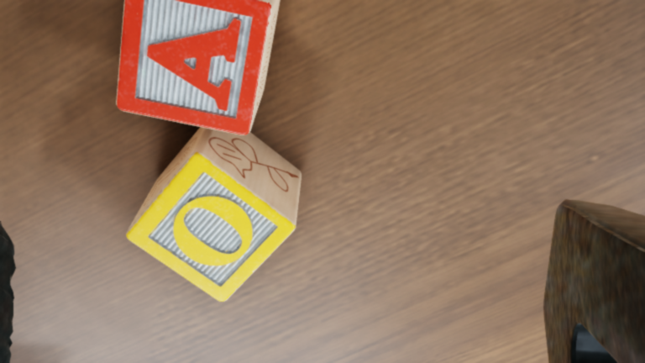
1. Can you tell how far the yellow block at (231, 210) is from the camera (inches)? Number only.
6.0
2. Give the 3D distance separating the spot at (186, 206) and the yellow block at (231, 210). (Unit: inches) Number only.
0.4
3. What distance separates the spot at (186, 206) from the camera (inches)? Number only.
6.0
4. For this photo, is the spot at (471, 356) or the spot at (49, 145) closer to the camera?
spot at (49, 145)
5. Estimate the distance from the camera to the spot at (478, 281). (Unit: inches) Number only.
7.7
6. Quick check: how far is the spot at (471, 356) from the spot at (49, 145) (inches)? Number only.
5.5
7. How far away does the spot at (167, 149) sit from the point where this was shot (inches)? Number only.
7.0
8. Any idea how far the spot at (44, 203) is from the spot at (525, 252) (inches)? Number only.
5.4
